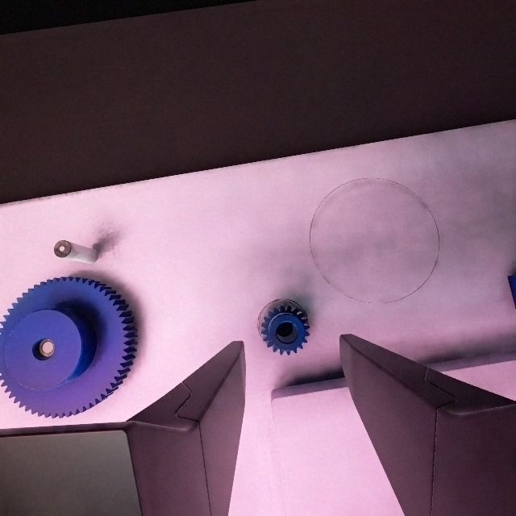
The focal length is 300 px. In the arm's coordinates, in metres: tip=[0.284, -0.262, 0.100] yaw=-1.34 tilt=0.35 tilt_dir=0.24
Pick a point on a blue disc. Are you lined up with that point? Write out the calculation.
Blue disc: at (103, 339)
Going straight down, the gripper lands at: (289, 346)
Gap right in the picture ≈ -0.082 m
Gap up in the picture ≈ 0.006 m
Picture right, in the arm's axes = (cos(yaw), sin(yaw)) = (cos(-1.34), sin(-1.34)) = (0.229, -0.973)
Picture up, in the arm's axes = (-sin(yaw), cos(yaw)) = (0.973, 0.229)
Move = gap right × picture right + gap up × picture up = -0.082 × (0.229, -0.973) + 0.006 × (0.973, 0.229) = (-0.013, 0.081) m
New position = tip + move = (0.284, -0.262) + (-0.013, 0.081) = (0.271, -0.181) m
Distance to move = √((-0.013)² + 0.081²) = 0.082 m
Lined up (within 0.02 m)? 0.082 ≥ 0.02, so no
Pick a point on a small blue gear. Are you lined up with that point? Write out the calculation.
Small blue gear: at (298, 321)
Going straight down, the gripper lands at: (289, 346)
Gap right in the picture ≈ 0.005 m
Gap up in the picture ≈ 0.009 m
Picture right, in the arm's axes = (cos(yaw), sin(yaw)) = (cos(-1.34), sin(-1.34)) = (0.229, -0.973)
Picture up, in the arm's axes = (-sin(yaw), cos(yaw)) = (0.973, 0.229)
Move = gap right × picture right + gap up × picture up = 0.005 × (0.229, -0.973) + 0.009 × (0.973, 0.229) = (0.010, -0.003) m
New position = tip + move = (0.284, -0.262) + (0.010, -0.003) = (0.294, -0.265) m
Distance to move = √(0.010² + (-0.003)²) = 0.010 m
Lined up (within 0.02 m)? 0.010 < 0.02, so yes
